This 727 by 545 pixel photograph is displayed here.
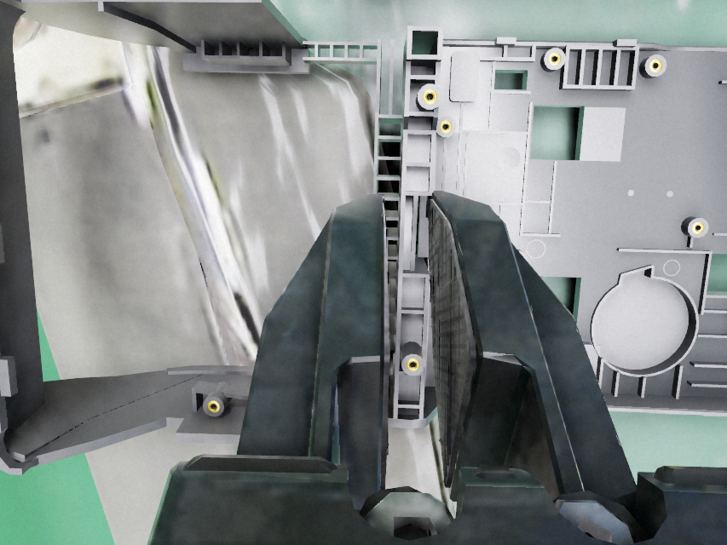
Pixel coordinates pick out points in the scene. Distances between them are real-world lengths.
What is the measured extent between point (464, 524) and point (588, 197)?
0.105 m

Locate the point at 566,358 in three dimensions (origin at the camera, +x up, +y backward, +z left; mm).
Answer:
(-10, -66, -24)

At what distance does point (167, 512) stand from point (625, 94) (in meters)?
0.118

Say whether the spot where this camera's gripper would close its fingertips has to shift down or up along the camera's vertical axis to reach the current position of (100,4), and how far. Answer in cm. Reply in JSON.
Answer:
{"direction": "up", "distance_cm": 2.4}

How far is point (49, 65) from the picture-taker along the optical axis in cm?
12.3

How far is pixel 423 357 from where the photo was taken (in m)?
0.107

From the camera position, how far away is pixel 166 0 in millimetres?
85

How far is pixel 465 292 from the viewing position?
0.215 feet

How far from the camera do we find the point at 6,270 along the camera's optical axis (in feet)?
0.309

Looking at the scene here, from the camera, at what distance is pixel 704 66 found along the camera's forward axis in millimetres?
114

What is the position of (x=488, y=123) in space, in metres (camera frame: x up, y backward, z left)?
(0.030, -0.116, -0.026)

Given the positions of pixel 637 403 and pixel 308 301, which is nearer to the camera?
pixel 308 301

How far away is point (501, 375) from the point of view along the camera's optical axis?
2.30 inches

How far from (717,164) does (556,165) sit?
0.108 feet

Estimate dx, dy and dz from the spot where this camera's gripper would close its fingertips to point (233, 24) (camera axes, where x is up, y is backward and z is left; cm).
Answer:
(2.6, 0.7, 3.2)

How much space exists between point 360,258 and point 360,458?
0.024 metres

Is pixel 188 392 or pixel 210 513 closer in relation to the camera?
pixel 210 513

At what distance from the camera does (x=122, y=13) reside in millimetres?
90

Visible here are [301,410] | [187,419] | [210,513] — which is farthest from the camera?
[187,419]

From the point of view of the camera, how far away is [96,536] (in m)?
0.155

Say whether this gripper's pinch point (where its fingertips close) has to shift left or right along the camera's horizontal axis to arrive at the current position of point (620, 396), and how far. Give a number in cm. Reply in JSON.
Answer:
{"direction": "right", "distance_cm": 4.7}

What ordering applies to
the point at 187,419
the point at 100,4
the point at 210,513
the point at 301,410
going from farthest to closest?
the point at 187,419 > the point at 100,4 > the point at 301,410 > the point at 210,513

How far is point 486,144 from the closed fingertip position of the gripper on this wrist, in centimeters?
2.2

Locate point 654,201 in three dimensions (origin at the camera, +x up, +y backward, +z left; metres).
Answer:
(0.015, -0.119, -0.061)

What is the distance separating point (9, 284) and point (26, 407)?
0.022 meters

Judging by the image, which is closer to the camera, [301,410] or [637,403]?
[301,410]
